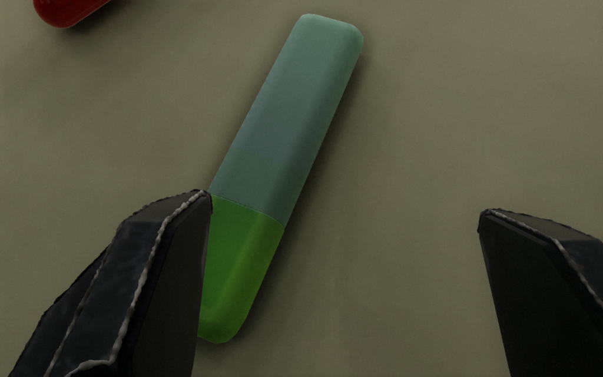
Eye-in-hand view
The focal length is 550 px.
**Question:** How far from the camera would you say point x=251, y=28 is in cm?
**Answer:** The distance between the lens and point x=251, y=28 is 20.4 cm.

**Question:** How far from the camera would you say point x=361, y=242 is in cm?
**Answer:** The distance between the lens and point x=361, y=242 is 16.8 cm.

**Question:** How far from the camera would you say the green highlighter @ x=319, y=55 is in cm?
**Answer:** The distance between the lens and the green highlighter @ x=319, y=55 is 17.9 cm.

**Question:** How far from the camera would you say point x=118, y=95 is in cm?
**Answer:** The distance between the lens and point x=118, y=95 is 19.7 cm.

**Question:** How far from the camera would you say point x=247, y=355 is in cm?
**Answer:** The distance between the lens and point x=247, y=355 is 15.8 cm.

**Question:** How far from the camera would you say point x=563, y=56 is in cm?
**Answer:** The distance between the lens and point x=563, y=56 is 18.9 cm.

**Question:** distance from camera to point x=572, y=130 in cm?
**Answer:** Point x=572, y=130 has a depth from the camera of 17.7 cm.

